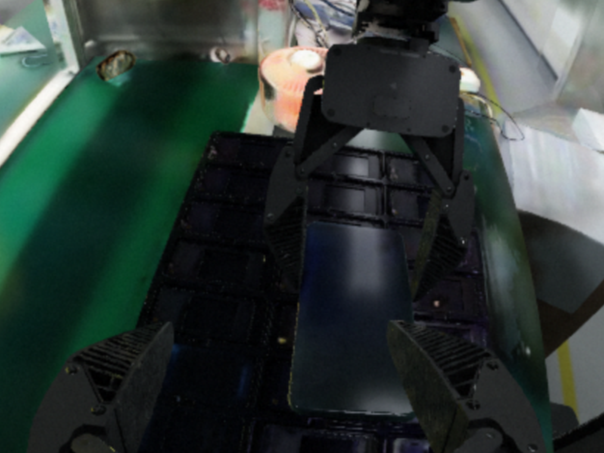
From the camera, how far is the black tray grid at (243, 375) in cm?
41.6 centimetres
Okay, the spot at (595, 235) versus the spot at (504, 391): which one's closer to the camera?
the spot at (504, 391)
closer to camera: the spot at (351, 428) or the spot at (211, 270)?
the spot at (351, 428)
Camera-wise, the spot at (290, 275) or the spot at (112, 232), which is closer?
the spot at (290, 275)
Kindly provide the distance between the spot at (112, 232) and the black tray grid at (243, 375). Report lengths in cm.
28.4 centimetres
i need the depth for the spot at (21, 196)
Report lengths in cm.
58.9 centimetres
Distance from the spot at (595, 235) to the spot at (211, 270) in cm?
71.4 centimetres
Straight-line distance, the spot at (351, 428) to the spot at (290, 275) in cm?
19.0 centimetres
